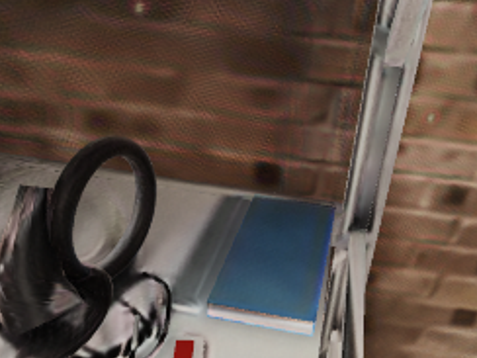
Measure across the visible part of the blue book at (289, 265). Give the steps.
True size ~ 10.6 cm
Edges: (227, 254), (324, 272)
Size in pixels = sqrt((324 - 227)**2 + (272 - 254)**2) = 99 px
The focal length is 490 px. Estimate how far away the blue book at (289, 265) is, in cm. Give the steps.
Distance = focal length * true size / size in pixels = 490 * 10.6 / 99 = 52.5 cm
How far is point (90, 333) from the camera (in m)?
0.418
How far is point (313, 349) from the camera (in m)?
0.462
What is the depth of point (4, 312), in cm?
40.1
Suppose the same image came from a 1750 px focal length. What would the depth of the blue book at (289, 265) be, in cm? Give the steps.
Distance = focal length * true size / size in pixels = 1750 * 10.6 / 99 = 187.4 cm
